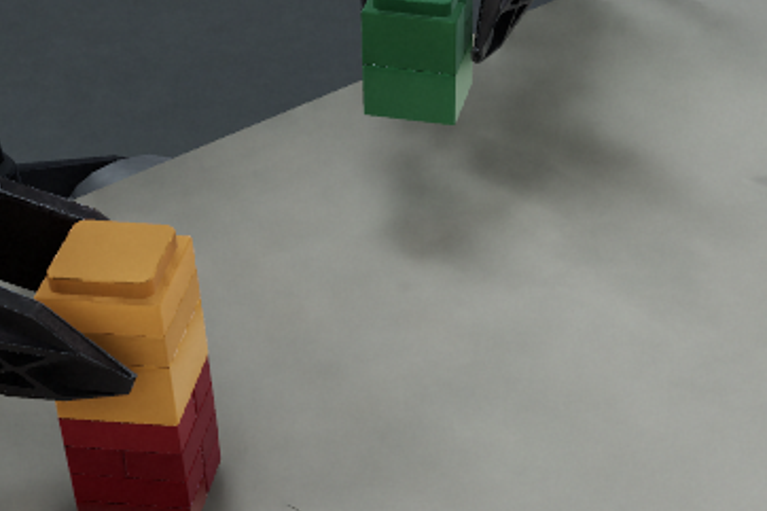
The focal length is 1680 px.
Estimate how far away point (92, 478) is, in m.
0.448
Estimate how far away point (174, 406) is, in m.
0.431
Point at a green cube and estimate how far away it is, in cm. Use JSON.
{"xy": [429, 87], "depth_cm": 56.4}
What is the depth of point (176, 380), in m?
0.431
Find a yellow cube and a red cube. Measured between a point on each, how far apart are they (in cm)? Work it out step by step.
Yellow cube: at (149, 270), depth ~ 41.6 cm
Red cube: at (132, 459), depth ~ 44.3 cm
Offset across the image ~ 5.0 cm
Depth offset = 44.3 - 41.6 = 2.7 cm
Straight-line distance = sqrt(offset across the image**2 + depth offset**2) = sqrt(5.0**2 + 2.7**2) = 5.7 cm
